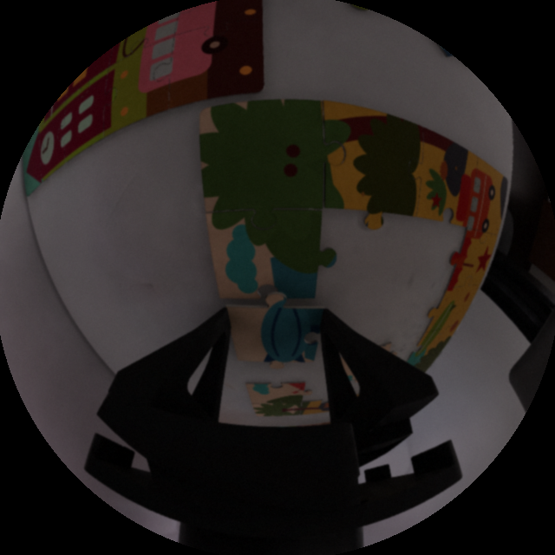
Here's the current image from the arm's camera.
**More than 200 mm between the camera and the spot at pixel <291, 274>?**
no

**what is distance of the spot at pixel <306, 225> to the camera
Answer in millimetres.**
92 mm

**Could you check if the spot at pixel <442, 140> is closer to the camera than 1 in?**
no

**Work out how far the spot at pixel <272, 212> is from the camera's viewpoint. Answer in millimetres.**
89 mm

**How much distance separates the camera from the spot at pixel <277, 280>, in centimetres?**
10.8 cm

